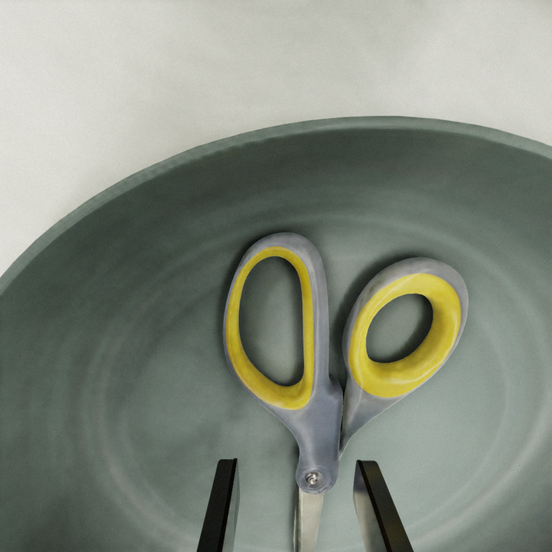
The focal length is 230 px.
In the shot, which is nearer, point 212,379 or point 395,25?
point 395,25

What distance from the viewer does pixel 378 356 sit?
0.098 m

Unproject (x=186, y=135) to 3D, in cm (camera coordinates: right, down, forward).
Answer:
(-3.0, -4.7, 7.7)

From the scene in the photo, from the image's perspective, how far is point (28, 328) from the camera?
6.7 centimetres

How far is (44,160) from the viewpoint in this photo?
7.8cm

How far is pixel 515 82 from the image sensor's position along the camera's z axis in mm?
75

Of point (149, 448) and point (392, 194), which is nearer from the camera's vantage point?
point (392, 194)

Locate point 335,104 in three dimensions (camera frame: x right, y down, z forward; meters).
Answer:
(0.019, -0.056, 0.076)

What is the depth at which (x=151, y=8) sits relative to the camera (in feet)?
0.221

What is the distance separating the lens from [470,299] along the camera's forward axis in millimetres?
93

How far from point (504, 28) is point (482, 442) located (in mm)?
170

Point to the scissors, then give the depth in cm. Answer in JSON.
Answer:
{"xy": [310, 411], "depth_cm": 9.0}

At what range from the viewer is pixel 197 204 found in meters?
0.064

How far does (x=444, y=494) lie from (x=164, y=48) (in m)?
0.235

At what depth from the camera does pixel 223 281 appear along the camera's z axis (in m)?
0.087

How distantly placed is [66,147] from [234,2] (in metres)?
0.070

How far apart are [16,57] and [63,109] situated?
17mm
